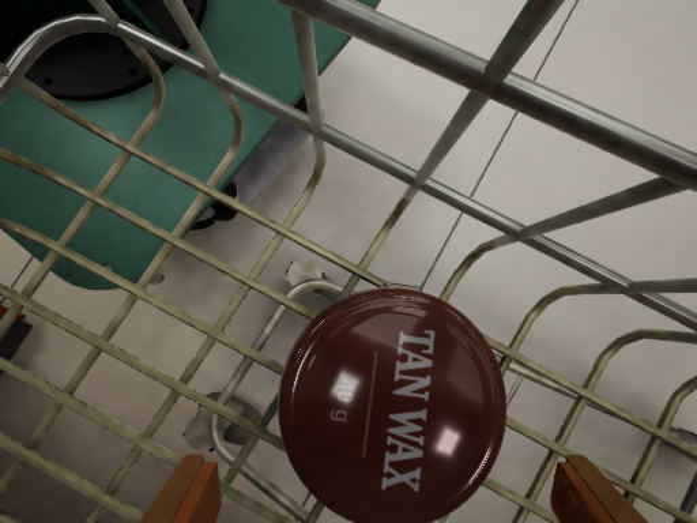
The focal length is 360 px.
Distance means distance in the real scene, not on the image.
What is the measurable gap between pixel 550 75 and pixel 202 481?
792mm

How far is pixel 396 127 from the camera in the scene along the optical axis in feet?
2.07

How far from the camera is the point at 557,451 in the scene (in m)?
0.12

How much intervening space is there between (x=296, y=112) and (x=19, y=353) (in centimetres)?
74.5

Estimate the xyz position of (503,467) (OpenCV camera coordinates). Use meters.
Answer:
(0.245, 0.327, 0.565)

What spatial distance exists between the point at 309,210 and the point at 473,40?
43.4cm

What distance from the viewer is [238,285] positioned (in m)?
0.60

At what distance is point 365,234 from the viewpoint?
609mm

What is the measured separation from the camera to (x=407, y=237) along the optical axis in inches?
23.96

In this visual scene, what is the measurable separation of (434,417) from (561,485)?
0.03 meters

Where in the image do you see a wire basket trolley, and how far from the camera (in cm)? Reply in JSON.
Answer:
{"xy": [624, 140], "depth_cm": 4.8}

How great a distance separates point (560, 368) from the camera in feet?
1.91

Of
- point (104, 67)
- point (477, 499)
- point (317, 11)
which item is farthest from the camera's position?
point (477, 499)

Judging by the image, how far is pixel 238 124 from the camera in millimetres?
118

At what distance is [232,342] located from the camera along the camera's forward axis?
118mm

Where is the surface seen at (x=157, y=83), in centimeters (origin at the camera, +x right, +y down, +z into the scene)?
(-6.4, -5.9, 11.9)

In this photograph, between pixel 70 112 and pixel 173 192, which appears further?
pixel 173 192

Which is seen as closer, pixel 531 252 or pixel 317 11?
pixel 317 11
